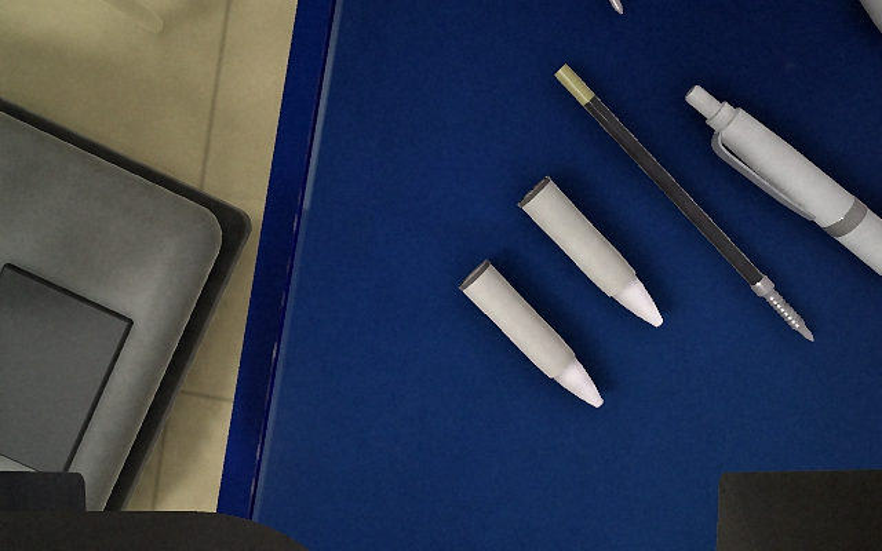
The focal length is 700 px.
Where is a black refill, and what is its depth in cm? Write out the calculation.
Pixel: (749, 272)
Endpoints: (559, 70), (813, 340)
Apparent span = √((813 − 559)² + (340 − 70)²) = 371 px
Actual span ≈ 10.8 cm
Distance from the camera = focal length × actual span ÷ apparent span = 700 × 10.8 ÷ 371 = 20.4 cm
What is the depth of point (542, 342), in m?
0.196
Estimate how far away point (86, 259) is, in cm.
75.0
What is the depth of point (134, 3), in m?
0.829
